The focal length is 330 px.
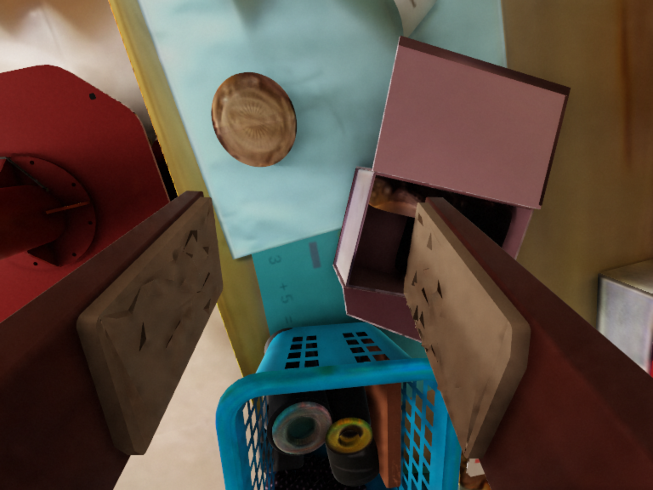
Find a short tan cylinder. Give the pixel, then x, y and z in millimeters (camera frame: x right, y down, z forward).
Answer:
(264, 124), at (-45, -88, 244)

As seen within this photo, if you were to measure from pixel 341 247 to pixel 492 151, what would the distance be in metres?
0.150

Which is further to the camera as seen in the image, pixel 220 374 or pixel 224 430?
pixel 220 374

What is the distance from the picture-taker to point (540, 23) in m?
0.298

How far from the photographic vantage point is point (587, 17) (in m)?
0.301

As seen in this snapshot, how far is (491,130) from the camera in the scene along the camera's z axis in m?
0.262

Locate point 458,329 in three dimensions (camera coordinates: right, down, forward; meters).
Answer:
(0.018, 0.012, 0.046)

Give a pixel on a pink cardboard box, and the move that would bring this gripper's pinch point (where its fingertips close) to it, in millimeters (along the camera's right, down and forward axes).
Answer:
[484, 156], offset (127, -70, 190)

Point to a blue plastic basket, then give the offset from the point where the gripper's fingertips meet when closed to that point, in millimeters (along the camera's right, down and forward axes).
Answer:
(402,366), offset (54, 81, 151)

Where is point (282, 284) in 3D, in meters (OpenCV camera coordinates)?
(-0.043, 0.039, 0.332)

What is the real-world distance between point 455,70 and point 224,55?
0.183 meters

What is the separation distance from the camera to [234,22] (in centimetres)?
26.9

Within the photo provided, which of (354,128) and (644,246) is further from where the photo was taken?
(644,246)

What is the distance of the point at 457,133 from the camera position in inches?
10.16

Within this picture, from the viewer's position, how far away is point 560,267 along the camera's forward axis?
36.5 cm

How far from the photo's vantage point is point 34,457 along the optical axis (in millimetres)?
29

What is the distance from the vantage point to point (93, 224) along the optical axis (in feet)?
2.477

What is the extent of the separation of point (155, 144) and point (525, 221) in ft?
2.648

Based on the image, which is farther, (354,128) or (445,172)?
(354,128)

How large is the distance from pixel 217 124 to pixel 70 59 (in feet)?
3.162
